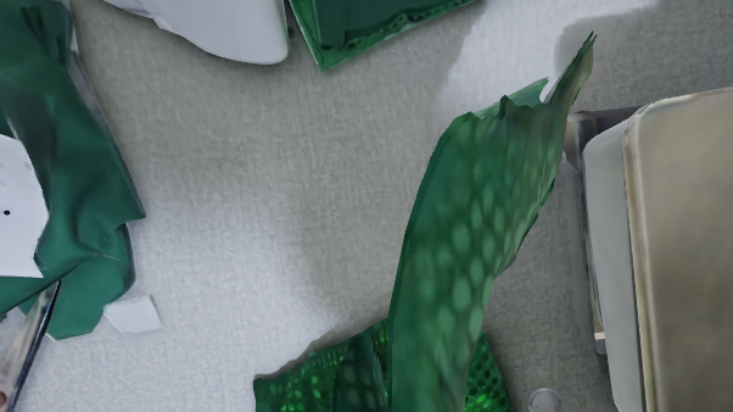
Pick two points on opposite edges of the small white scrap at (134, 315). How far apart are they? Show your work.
Actual size ≈ 3.9 cm
Opposite edges: (109, 321), (155, 311)
Size in pixels = sqrt((155 - 109)^2 + (321 - 311)^2) = 47 px
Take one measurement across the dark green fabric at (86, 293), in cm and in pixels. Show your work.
Actual size ≈ 10.1 cm
Opposite edges: (48, 337), (131, 245)
Size in pixels = sqrt((131 - 48)^2 + (337 - 245)^2) = 124 px
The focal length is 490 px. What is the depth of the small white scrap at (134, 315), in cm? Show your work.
Depth = focal length * actual size / size in pixels = 490 * 3.9 / 47 = 40.7 cm
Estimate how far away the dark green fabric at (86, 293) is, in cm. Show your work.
Depth = focal length * actual size / size in pixels = 490 * 10.1 / 124 = 39.9 cm
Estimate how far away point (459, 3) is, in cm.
35.3
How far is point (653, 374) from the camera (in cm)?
27.1
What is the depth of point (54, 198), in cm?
34.6
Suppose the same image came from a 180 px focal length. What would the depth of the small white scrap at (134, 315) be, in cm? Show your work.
Depth = focal length * actual size / size in pixels = 180 * 3.9 / 47 = 14.9 cm
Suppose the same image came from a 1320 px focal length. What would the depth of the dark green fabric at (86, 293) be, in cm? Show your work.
Depth = focal length * actual size / size in pixels = 1320 * 10.1 / 124 = 107.5 cm
